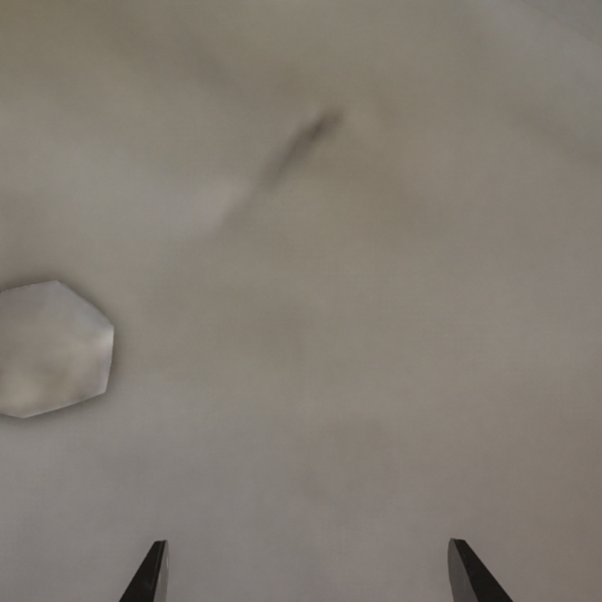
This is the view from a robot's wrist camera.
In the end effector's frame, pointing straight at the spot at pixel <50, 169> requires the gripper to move up.
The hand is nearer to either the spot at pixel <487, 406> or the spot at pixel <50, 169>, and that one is the spot at pixel <487, 406>.
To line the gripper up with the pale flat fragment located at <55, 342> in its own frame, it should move 54 mm left and 11 mm up.
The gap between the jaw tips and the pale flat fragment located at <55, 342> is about 76 mm.
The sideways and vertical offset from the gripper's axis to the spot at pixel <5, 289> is 67 mm left and 19 mm up.
